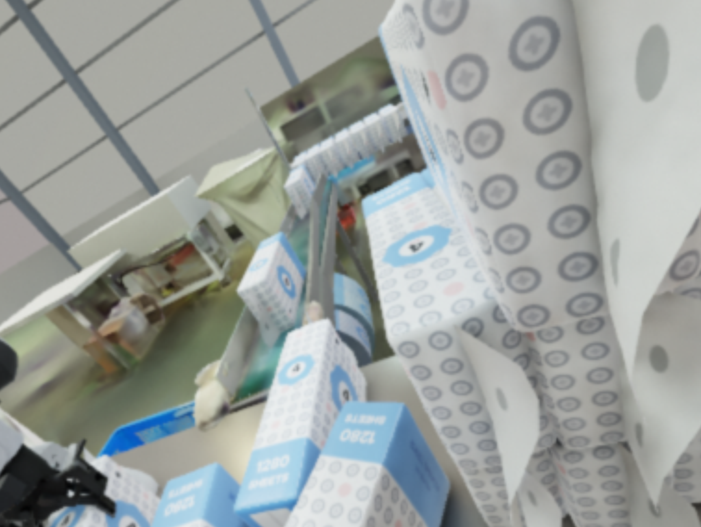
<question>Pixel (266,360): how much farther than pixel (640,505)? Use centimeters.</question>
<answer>62.1 cm</answer>
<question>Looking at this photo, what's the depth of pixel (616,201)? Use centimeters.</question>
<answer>13.9 cm</answer>
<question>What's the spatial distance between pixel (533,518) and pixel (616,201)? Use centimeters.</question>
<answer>31.6 cm</answer>
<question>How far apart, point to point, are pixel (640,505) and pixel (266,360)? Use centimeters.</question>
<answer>76.0 cm</answer>
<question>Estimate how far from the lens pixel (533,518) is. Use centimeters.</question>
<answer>32.6 cm</answer>
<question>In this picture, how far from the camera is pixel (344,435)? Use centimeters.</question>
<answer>40.2 cm</answer>
